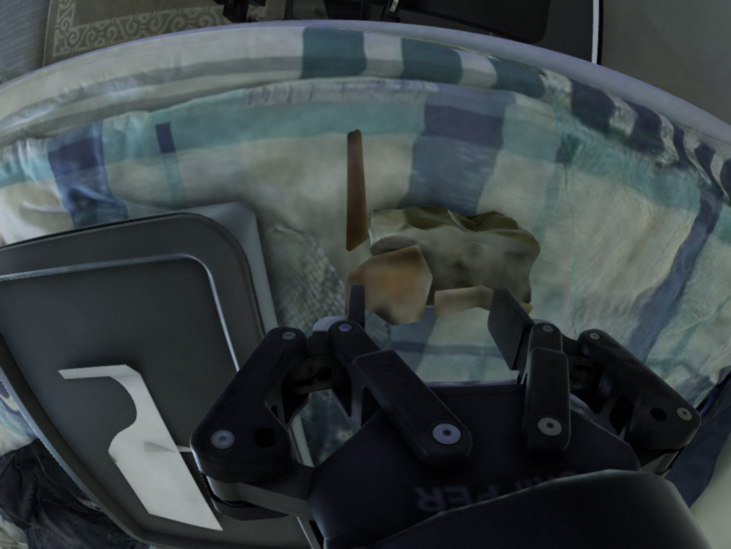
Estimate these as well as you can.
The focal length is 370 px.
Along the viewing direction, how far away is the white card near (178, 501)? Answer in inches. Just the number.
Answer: 9.8
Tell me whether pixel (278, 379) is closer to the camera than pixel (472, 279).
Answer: Yes
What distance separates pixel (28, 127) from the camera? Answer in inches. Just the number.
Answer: 8.0
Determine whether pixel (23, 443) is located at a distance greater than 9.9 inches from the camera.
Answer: Yes
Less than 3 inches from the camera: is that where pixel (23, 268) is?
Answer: No
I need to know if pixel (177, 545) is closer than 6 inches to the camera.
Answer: No
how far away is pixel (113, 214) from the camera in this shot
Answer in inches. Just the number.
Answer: 10.4
